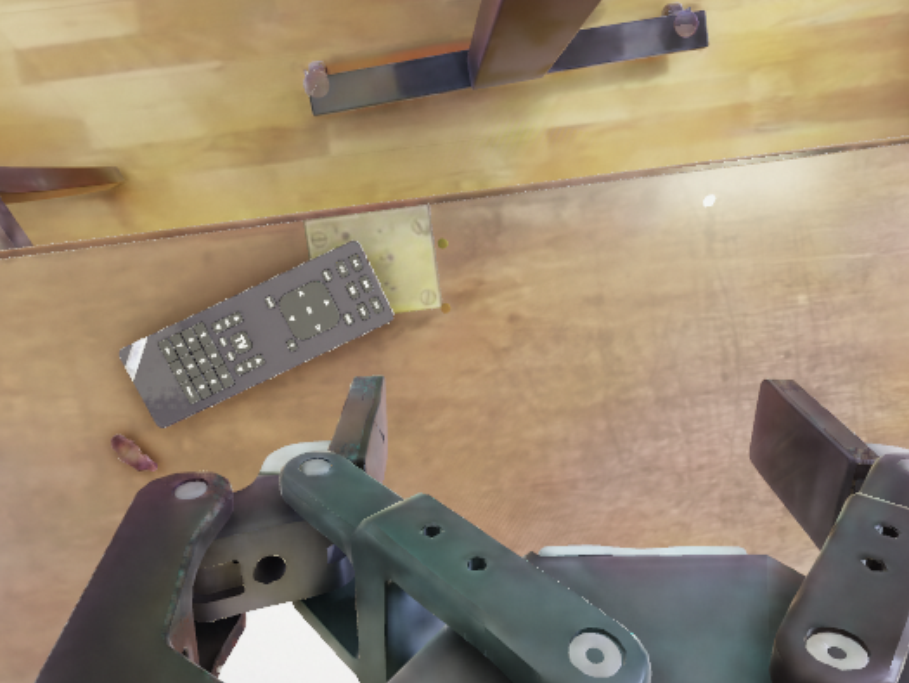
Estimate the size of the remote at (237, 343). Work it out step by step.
True span ≈ 16.0 cm
Edges: (138, 390), (377, 278)
Span in the image = √((377 − 138)² + (390 − 278)²) = 264 px
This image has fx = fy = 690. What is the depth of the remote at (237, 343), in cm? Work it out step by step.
Distance from the camera = focal length × true span ÷ span in the image = 690 × 16.0 ÷ 264 = 41.8 cm
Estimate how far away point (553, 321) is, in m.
0.46
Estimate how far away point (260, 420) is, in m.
0.46
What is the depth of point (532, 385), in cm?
46.5
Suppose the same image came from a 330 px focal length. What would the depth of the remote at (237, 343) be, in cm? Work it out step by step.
Distance from the camera = focal length × true span ÷ span in the image = 330 × 16.0 ÷ 264 = 20.0 cm
